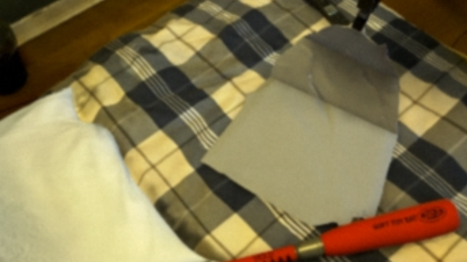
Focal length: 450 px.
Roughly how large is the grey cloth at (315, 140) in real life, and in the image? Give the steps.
Real size ~ 41.2 cm
Endpoints: (276, 206), (375, 43)
Size in pixels = sqrt((375 - 276)**2 + (206 - 43)**2) = 191 px
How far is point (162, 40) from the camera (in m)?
1.24
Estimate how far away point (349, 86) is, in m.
1.08
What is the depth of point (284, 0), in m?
1.37
